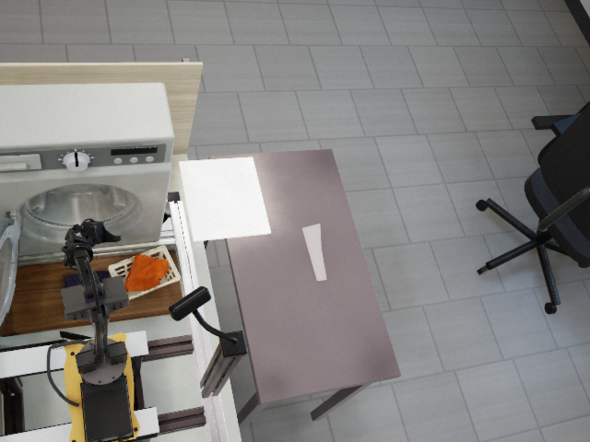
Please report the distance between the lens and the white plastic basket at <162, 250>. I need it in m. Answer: 1.59 meters.
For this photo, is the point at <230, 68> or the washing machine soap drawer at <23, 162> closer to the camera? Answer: The washing machine soap drawer at <23, 162>.
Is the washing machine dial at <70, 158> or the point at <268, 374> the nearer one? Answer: The washing machine dial at <70, 158>.
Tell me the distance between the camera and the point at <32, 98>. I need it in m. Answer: 1.21 meters.
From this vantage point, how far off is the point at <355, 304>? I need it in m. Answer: 1.86 meters.
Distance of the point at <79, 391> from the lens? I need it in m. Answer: 1.34 meters.
